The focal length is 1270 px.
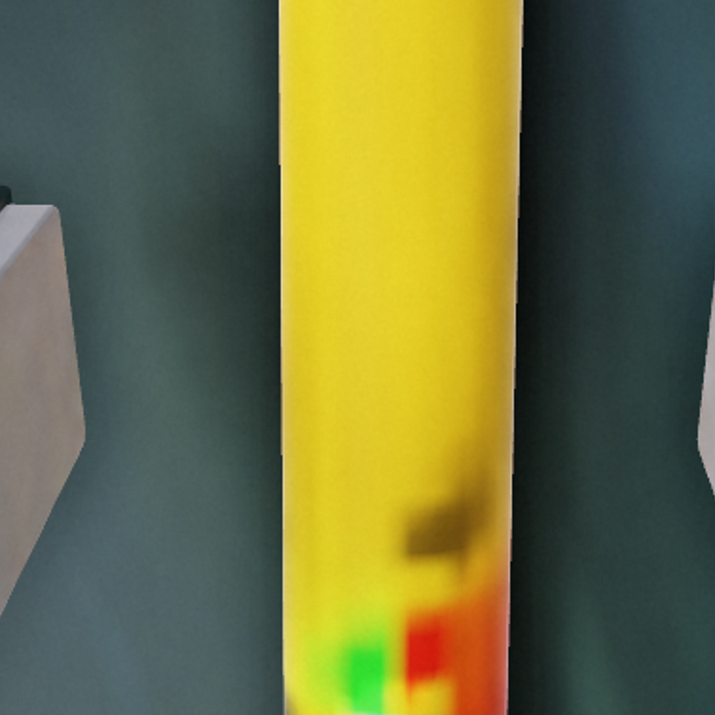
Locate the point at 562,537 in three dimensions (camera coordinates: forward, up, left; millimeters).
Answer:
(106, -15, -17)

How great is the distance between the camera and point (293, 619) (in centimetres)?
9.4

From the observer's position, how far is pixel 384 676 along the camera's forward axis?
9.0 centimetres

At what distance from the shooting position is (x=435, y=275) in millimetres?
84

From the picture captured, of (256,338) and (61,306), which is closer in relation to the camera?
(61,306)

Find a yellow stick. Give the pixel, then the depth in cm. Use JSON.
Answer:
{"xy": [372, 475], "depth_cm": 8.7}

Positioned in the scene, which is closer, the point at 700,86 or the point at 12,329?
the point at 12,329

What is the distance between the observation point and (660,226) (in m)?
0.100

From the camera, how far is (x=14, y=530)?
0.074 meters

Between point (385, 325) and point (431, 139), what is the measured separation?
1.3 cm

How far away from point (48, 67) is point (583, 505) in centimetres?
5.5

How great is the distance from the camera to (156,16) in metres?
0.099

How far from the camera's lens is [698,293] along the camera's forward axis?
0.331ft

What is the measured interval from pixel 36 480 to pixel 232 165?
0.033 metres

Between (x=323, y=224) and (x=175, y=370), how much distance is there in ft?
0.082

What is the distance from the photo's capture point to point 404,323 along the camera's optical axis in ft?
0.278

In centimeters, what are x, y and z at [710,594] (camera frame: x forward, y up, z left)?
(10.6, -2.0, -3.0)
